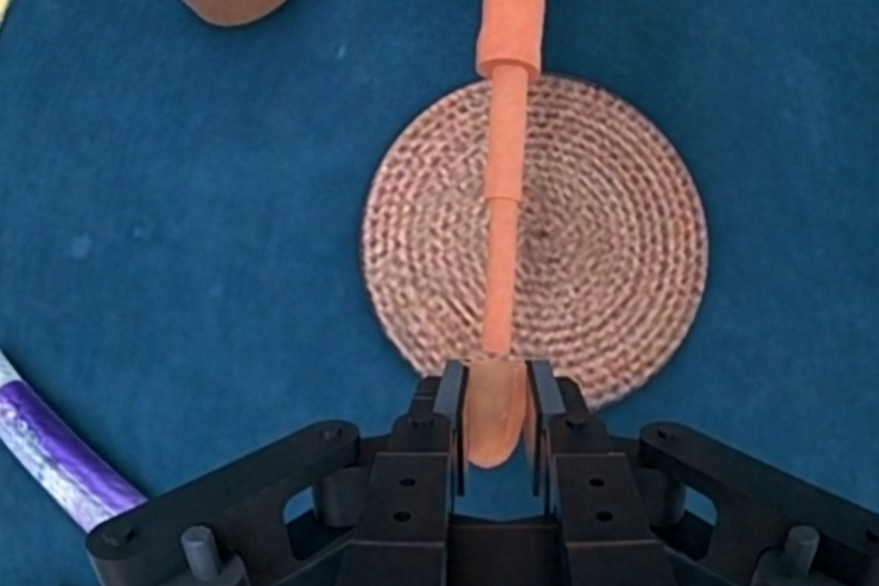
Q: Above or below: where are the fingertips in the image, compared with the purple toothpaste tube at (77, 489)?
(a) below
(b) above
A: b
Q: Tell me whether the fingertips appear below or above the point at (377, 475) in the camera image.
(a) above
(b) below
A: a
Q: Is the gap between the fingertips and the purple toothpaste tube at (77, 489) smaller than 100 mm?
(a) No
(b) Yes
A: a
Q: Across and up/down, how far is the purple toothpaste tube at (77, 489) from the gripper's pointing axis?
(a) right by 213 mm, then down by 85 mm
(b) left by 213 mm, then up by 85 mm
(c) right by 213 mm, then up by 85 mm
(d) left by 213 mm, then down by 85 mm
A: d
